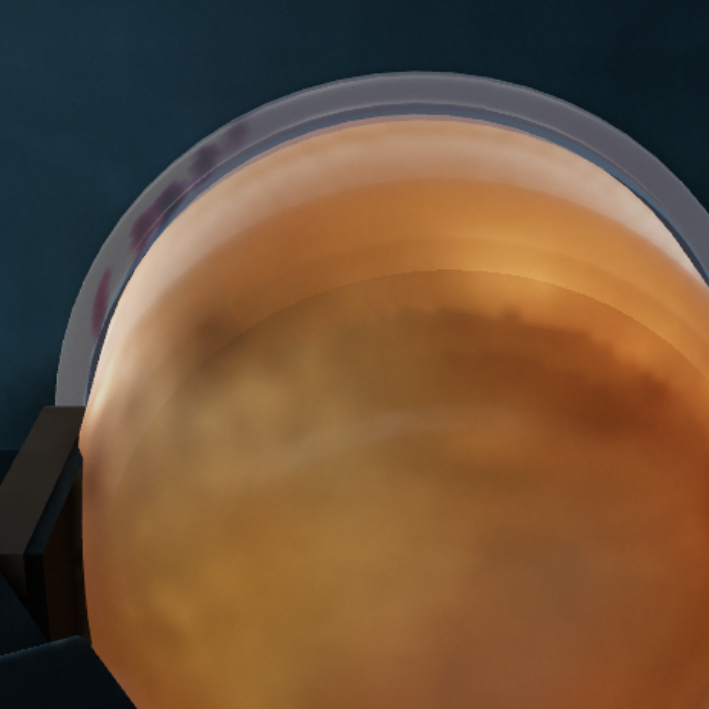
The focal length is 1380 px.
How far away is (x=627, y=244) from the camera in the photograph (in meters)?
0.129

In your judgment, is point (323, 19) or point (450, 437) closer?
point (450, 437)

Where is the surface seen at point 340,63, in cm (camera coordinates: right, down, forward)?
(-0.2, -3.2, 15.7)

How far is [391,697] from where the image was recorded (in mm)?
126

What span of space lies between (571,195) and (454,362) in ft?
0.087

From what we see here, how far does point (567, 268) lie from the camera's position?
0.123m

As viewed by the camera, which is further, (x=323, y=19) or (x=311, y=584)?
(x=323, y=19)

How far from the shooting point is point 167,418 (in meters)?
0.124

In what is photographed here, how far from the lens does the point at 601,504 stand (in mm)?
121

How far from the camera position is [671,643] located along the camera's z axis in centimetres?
12.6

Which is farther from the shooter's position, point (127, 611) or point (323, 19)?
point (323, 19)

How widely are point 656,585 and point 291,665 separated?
0.111 feet

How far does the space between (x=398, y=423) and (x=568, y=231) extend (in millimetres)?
24

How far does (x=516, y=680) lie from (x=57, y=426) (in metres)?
0.053

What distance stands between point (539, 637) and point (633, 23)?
0.233 ft

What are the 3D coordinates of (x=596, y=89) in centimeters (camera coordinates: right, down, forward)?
(2.7, -3.0, 15.8)

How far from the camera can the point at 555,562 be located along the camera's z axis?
122 mm

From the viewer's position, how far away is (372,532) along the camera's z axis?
0.121 m

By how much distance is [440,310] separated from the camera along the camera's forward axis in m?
0.119

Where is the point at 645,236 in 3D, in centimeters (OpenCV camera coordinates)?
(2.8, -1.1, 13.5)
